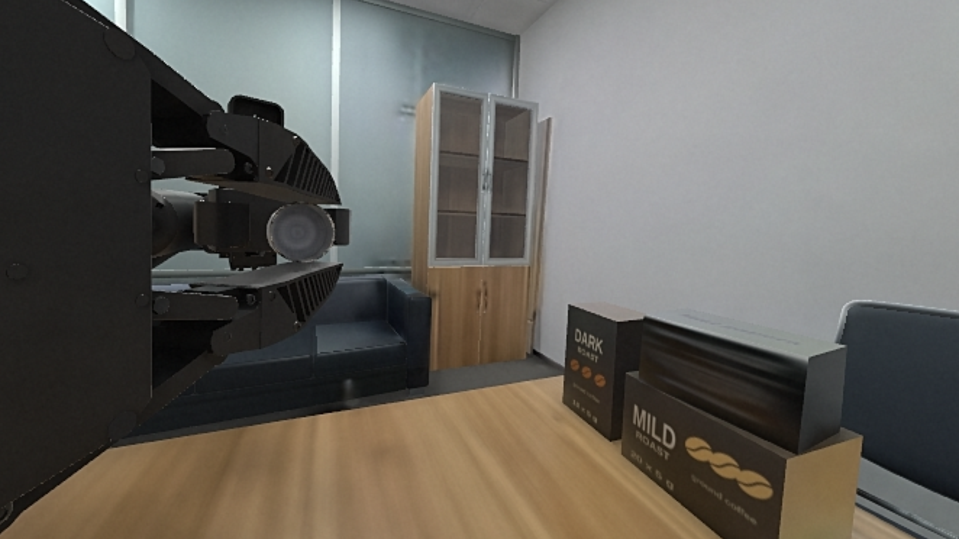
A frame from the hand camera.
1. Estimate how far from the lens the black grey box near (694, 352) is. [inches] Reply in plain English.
The black grey box near (694, 352) has a depth from the camera of 12.5 in.
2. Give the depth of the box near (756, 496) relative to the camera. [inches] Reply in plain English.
From the viewpoint of this photo, the box near (756, 496) is 10.4 in away.
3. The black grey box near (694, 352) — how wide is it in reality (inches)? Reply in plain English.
The black grey box near (694, 352) measures 3.8 in across.
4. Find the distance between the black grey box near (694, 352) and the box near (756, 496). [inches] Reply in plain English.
The segment joining the black grey box near (694, 352) and the box near (756, 496) has a length of 4.4 in.
